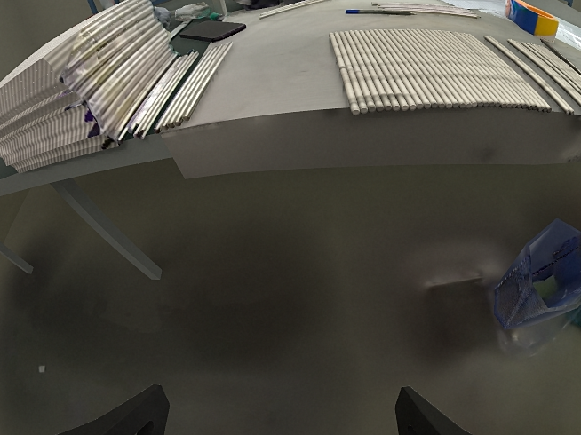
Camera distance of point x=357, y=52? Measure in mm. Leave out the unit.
318
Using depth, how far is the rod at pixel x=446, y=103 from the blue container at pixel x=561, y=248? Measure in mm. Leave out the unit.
810
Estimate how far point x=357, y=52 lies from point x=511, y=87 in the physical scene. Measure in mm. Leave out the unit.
200
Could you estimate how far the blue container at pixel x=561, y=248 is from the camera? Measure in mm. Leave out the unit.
611
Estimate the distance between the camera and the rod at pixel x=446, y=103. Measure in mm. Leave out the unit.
238
